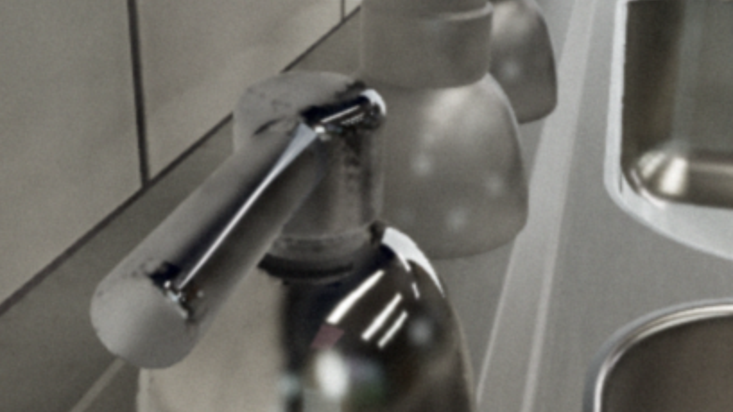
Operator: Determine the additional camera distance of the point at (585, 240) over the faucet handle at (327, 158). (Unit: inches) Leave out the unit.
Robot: 5.1
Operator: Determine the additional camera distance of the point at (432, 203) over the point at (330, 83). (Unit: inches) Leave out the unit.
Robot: 3.5
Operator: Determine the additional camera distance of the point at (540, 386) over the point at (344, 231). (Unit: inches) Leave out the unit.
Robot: 2.3
